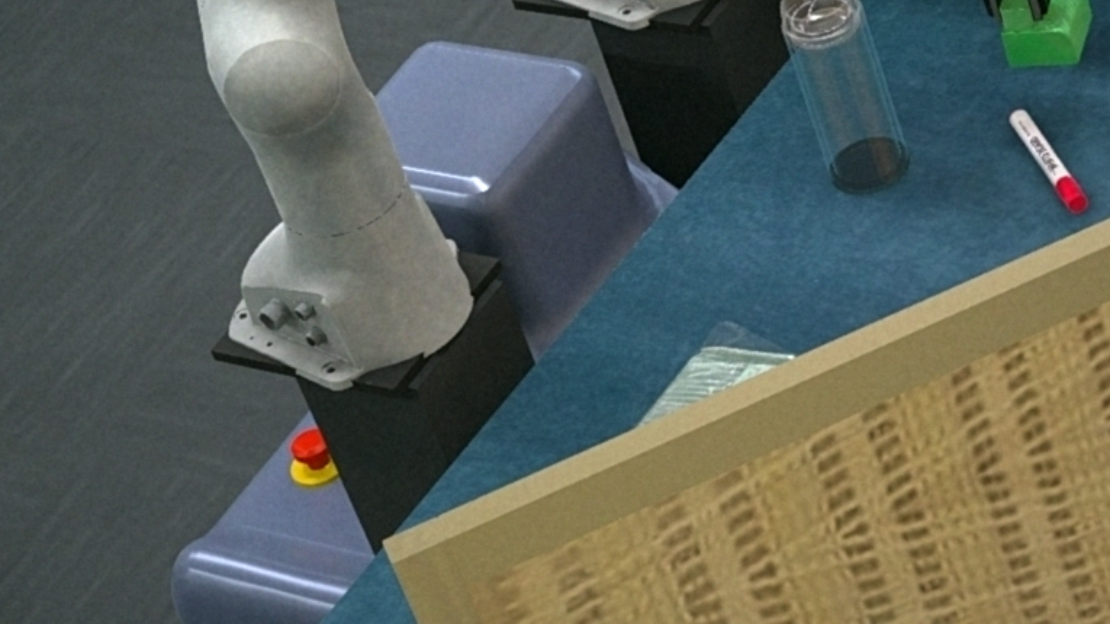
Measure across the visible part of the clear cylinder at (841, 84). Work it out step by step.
Physical size ~ 7.0 cm
Edges: (803, 97), (882, 72)
Apparent size = sqrt((882 - 803)**2 + (97 - 72)**2) = 83 px
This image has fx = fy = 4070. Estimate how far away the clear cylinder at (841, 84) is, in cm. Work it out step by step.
Depth = focal length * physical size / apparent size = 4070 * 7.0 / 83 = 343.3 cm
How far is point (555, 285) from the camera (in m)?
3.714
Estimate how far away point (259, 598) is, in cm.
390.1
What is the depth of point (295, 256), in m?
3.436
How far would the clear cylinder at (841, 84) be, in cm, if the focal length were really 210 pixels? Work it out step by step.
Depth = focal length * physical size / apparent size = 210 * 7.0 / 83 = 17.7 cm
